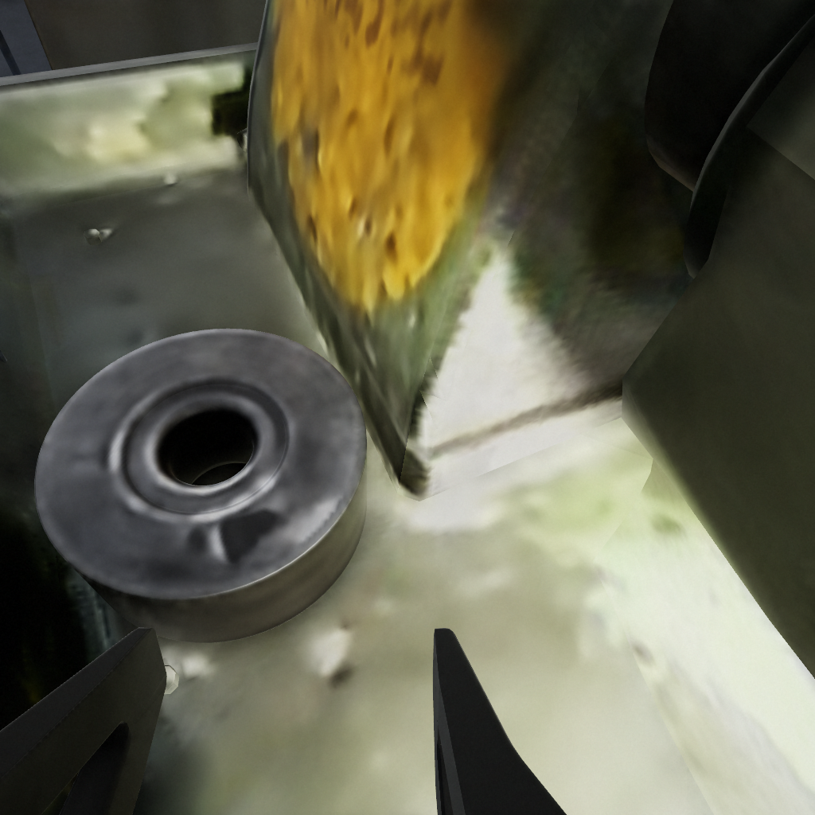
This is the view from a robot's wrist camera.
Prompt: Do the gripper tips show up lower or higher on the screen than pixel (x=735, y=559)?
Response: The gripper tips are lower in the 2D image.

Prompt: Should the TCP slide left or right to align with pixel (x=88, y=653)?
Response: I'm going with left.

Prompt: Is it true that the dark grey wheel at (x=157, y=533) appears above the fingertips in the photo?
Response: Yes.

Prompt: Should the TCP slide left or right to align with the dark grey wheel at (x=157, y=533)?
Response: I'm going with left.

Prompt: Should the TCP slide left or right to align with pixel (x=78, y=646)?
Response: I'm going with left.

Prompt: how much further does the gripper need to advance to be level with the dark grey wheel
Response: 2 inches in the pointing direction.

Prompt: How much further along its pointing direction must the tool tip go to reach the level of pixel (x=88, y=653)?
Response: Still 2 inches.

